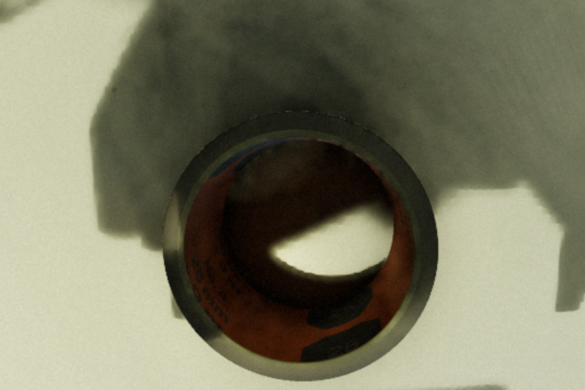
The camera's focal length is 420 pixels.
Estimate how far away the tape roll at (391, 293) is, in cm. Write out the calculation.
Physical size ≈ 4.5 cm
Opposite edges: (162, 246), (438, 246)
Size in the image = 438 − 162 = 276 px
Depth = focal length × physical size ÷ size in the image = 420 × 4.5 ÷ 276 = 6.8 cm
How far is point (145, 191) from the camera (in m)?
0.09
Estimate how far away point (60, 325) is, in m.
0.10
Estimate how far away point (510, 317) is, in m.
0.10
